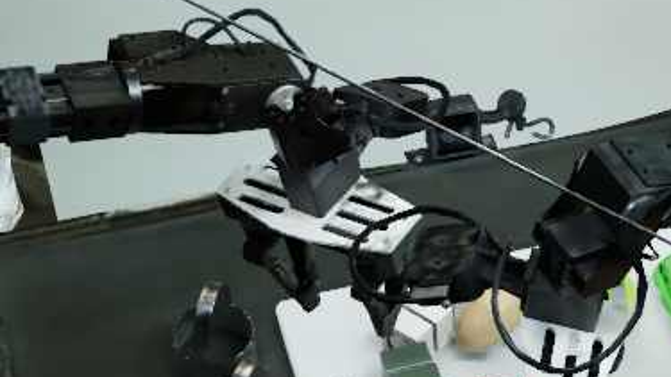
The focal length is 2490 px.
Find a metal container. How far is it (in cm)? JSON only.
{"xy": [192, 324], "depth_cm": 198.2}
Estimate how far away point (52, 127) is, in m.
1.542
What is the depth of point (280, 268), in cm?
175.4
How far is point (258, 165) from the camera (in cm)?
173.8
